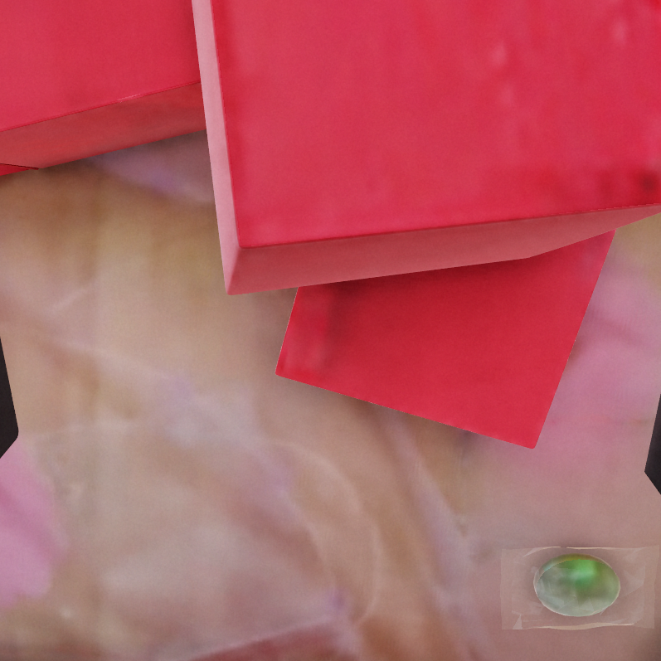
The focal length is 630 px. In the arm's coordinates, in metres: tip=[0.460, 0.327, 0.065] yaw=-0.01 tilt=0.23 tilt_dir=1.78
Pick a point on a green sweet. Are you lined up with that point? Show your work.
Green sweet: at (548, 600)
Spot straight below the gripper: (351, 292)
Error right in the image ≈ 0.068 m
Error up in the image ≈ -0.099 m
Image right, in the arm's axes = (cos(yaw), sin(yaw)) = (cos(-0.01), sin(-0.01)) = (1.000, -0.010)
Image up, in the arm's axes = (-sin(yaw), cos(yaw)) = (0.010, 1.000)
Move = error right · image right + error up · image up = 0.068 · (1.000, -0.010) + (-0.099) · (0.010, 1.000) = (0.067, -0.100) m
Goal = tip + move = (0.460, 0.327) + (0.067, -0.100) = (0.527, 0.227) m
Distance to move = √(0.067² + (-0.100)²) = 0.120 m
Lined up (within 0.02 m)? 0.120 ≥ 0.02, so no
